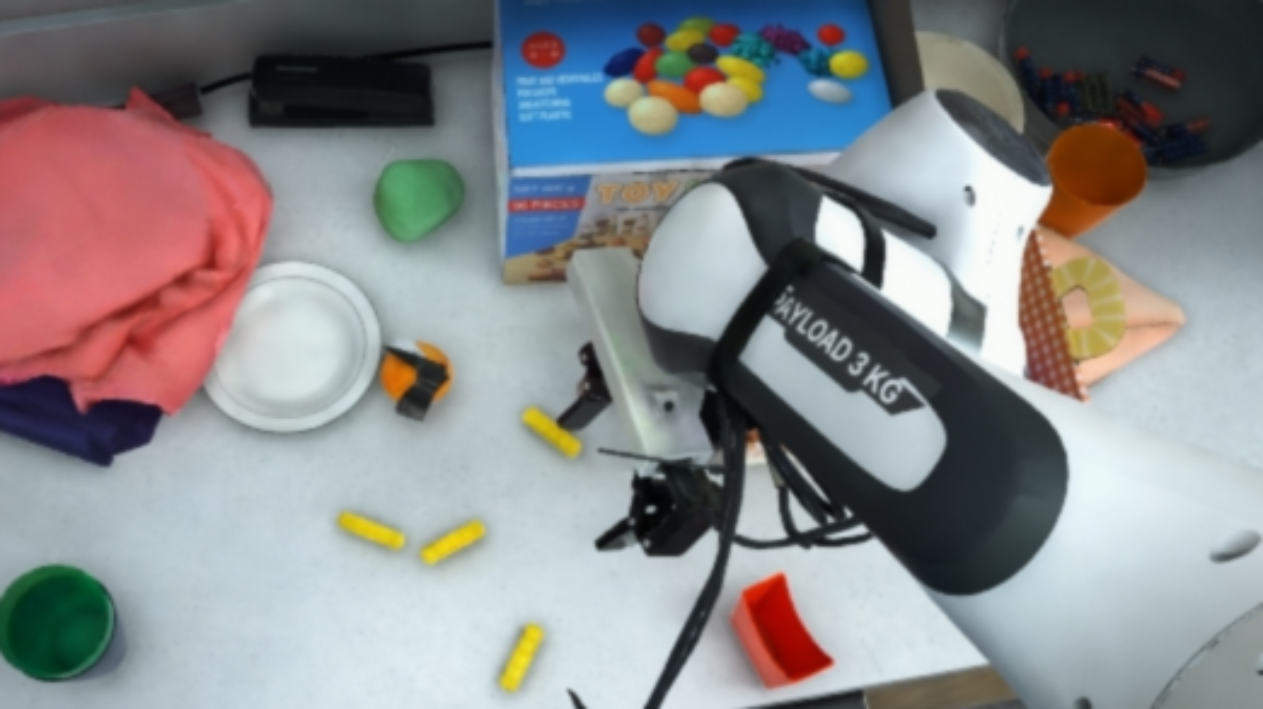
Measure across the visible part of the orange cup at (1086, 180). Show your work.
Real size ≈ 7.9 cm
Opposite edges: (1055, 137), (1111, 215)
Apparent size = √((1111 - 1055)² + (215 - 137)²) = 96 px
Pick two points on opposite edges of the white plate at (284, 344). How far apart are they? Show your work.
Real size ≈ 15.2 cm
Opposite edges: (263, 433), (338, 271)
Apparent size = √((338 - 263)² + (433 - 271)²) = 179 px
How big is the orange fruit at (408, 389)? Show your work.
Real size ≈ 6.0 cm
Opposite edges: (400, 415), (424, 343)
Apparent size = √((424 - 400)² + (415 - 343)²) = 76 px
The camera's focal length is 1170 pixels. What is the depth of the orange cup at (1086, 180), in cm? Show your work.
Depth = focal length · real size / apparent size = 1170 · 7.9 / 96 = 96.3 cm
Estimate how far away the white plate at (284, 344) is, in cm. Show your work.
Depth = focal length · real size / apparent size = 1170 · 15.2 / 179 = 99.4 cm
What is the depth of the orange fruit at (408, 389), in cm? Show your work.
Depth = focal length · real size / apparent size = 1170 · 6.0 / 76 = 92.4 cm
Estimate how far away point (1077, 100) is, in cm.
105.0
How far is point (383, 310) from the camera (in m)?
0.988
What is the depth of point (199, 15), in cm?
97.2
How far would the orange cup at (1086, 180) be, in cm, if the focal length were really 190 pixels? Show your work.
Depth = focal length · real size / apparent size = 190 · 7.9 / 96 = 15.6 cm
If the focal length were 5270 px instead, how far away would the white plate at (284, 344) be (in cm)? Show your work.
Depth = focal length · real size / apparent size = 5270 · 15.2 / 179 = 447.5 cm
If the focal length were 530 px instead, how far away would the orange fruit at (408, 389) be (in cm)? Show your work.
Depth = focal length · real size / apparent size = 530 · 6.0 / 76 = 41.8 cm
